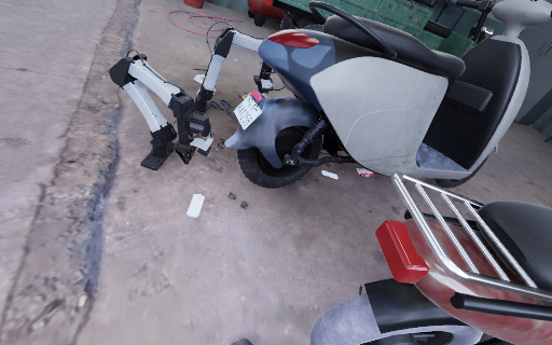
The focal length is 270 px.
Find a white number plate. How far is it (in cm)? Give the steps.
Location: (252, 110)
Edges: (238, 120), (255, 103)
Size in pixels = √((255 - 238)² + (120 - 103)²) = 24 px
True size ≈ 8.9 cm
Distance from the camera = focal length × true size / size in pixels = 270 × 8.9 / 24 = 100.1 cm
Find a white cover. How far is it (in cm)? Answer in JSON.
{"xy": [194, 203], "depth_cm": 103.9}
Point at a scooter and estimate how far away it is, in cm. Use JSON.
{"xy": [352, 87], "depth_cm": 92.2}
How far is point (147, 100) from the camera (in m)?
1.03
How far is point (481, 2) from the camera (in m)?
1.33
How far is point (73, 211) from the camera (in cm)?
89.4
